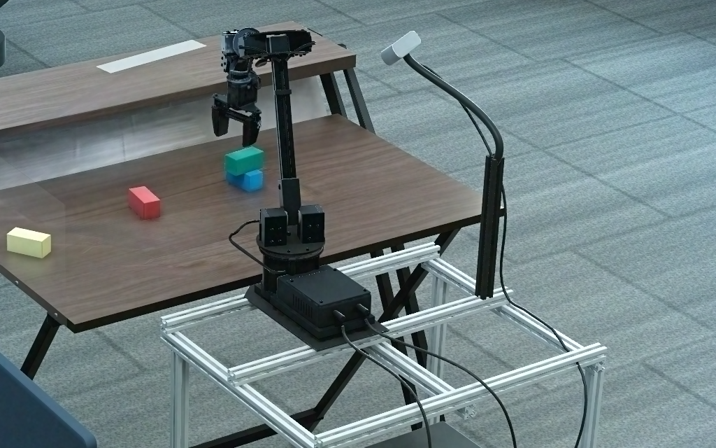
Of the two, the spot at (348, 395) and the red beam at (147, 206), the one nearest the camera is the red beam at (147, 206).
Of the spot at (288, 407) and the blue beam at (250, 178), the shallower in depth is the blue beam at (250, 178).
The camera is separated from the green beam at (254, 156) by eleven feet.
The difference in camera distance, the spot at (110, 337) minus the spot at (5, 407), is six feet.
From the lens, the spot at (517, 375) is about ten feet away.
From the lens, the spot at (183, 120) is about twelve feet away.
